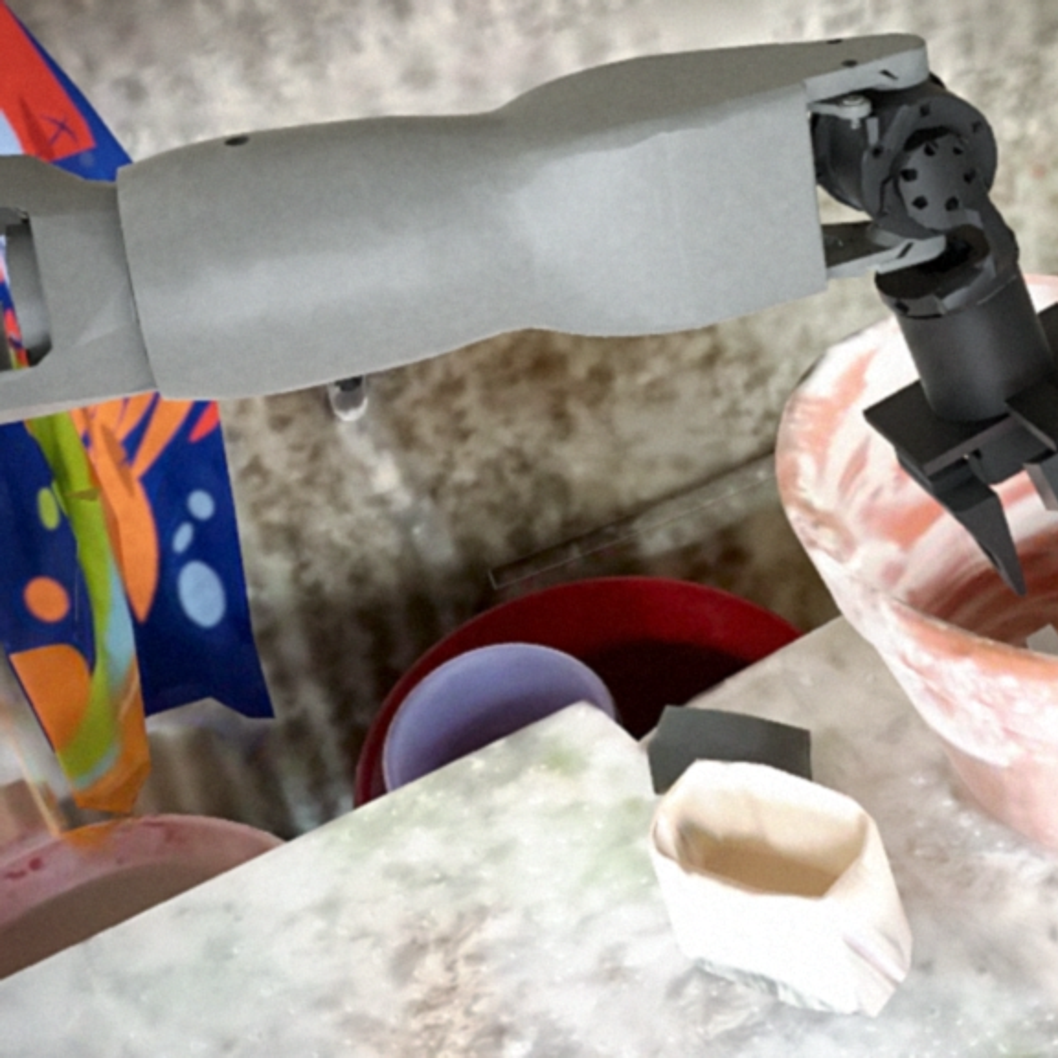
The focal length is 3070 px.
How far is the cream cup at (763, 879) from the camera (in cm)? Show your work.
Actual span ≈ 13.0 cm
Endpoints: (648, 836), (910, 934)
Span in the image = √((910 - 648)² + (934 - 836)²) = 280 px
Distance = focal length · actual span / span in the image = 3070 · 13.0 / 280 = 142.5 cm
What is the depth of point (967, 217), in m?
1.249
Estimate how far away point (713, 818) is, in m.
1.423
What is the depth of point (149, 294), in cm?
119.5
